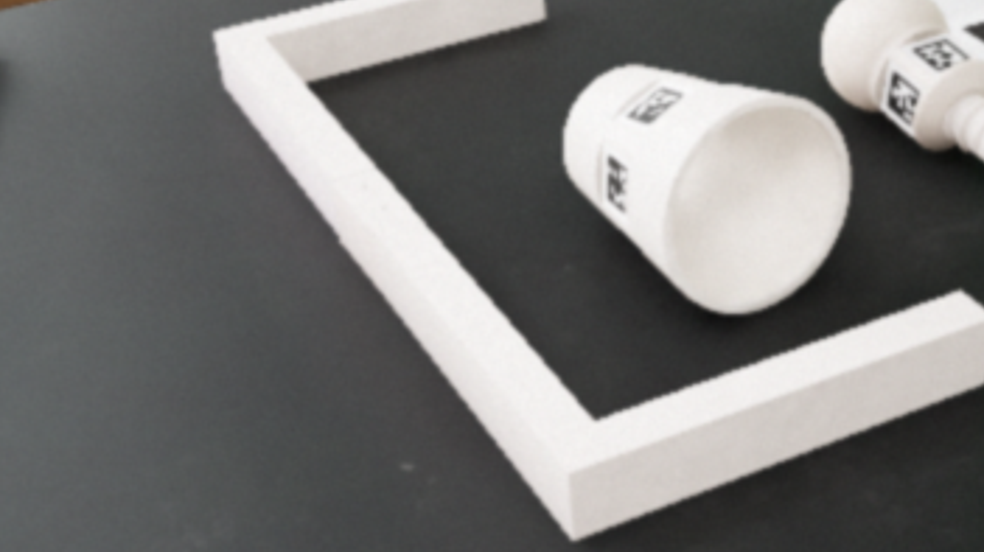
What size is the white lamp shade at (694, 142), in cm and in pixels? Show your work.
Physical size ~ 11.6 cm
Edges: (619, 67), (818, 265)
Apparent size = sqrt((818 - 619)**2 + (265 - 67)**2) = 281 px
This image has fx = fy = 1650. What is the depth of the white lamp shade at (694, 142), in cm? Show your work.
Depth = focal length * physical size / apparent size = 1650 * 11.6 / 281 = 68.1 cm
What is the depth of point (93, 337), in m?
0.655
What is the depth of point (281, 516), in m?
0.562
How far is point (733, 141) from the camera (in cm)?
68.3
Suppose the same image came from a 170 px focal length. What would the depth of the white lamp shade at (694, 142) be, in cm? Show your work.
Depth = focal length * physical size / apparent size = 170 * 11.6 / 281 = 7.0 cm
